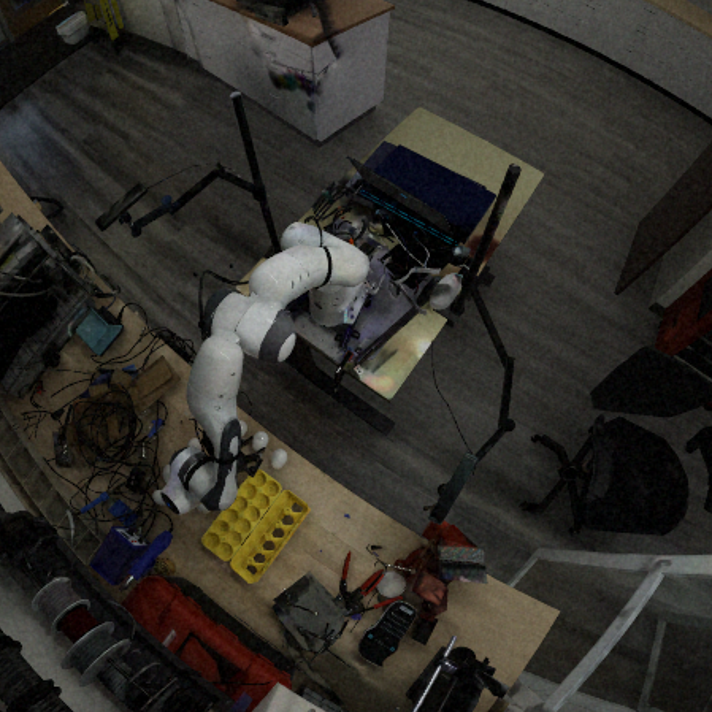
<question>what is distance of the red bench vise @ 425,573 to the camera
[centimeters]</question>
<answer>I'd estimate 110.6 centimetres.</answer>
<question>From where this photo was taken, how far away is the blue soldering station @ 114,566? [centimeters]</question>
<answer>The camera is 108.4 centimetres from the blue soldering station @ 114,566.</answer>
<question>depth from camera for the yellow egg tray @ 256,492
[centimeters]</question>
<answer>Around 128.7 centimetres.</answer>
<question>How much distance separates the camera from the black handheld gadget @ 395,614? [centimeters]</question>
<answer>About 113.9 centimetres from the camera.</answer>
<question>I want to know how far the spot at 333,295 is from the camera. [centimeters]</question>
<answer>129.9 centimetres or so.</answer>
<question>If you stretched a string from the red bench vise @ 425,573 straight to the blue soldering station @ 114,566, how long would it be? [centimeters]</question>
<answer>Around 85.2 centimetres, point to point.</answer>
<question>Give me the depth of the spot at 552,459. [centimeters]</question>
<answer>About 222.8 centimetres.</answer>
